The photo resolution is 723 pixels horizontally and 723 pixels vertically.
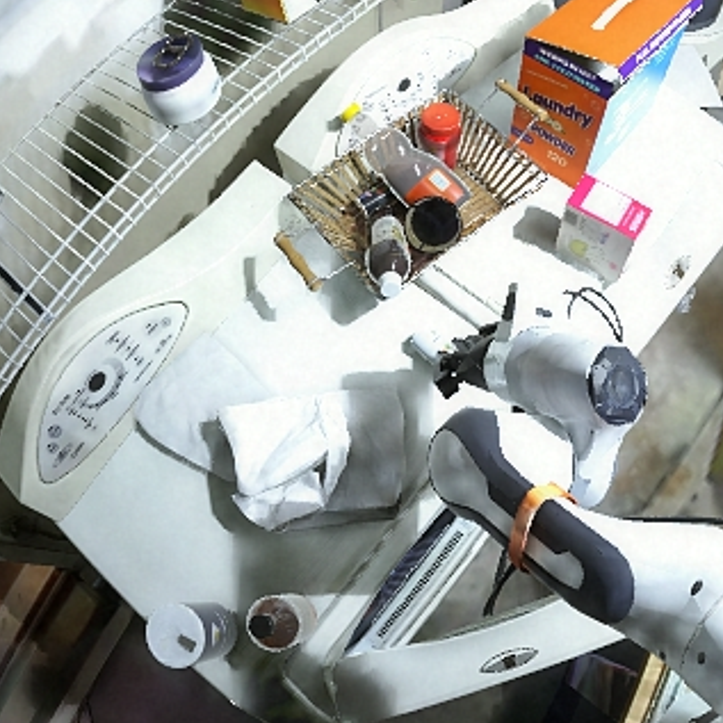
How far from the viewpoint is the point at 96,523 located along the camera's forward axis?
3.138 ft

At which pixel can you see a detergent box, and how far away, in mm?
(619,23), 807 mm

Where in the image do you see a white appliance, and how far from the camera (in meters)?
(653,283), 1.020 meters

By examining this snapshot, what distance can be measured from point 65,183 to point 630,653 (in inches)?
70.58

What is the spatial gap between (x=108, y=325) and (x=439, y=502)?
56.9 centimetres

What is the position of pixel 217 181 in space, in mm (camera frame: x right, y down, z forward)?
(-329, -400, 1375)

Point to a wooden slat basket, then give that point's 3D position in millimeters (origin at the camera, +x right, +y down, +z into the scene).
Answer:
[475,215], at (182, -243, 1027)

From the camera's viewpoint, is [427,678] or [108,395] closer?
[427,678]

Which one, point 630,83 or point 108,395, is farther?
point 108,395

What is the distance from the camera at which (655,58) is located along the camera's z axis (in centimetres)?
86.8

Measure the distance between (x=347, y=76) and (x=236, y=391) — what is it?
0.55 metres

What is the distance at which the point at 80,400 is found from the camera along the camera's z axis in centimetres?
92.1

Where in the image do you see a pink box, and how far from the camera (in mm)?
(605, 220), 860 mm

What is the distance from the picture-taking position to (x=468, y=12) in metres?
1.14

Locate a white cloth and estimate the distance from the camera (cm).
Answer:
(354,464), 90.9 cm

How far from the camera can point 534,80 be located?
2.951 ft

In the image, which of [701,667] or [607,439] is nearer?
[701,667]

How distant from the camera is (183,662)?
2.415ft

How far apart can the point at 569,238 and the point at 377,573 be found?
596 millimetres

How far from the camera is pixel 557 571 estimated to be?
417 millimetres

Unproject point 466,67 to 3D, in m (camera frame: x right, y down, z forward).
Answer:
(0.174, -0.561, 1.115)

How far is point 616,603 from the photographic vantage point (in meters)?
0.37
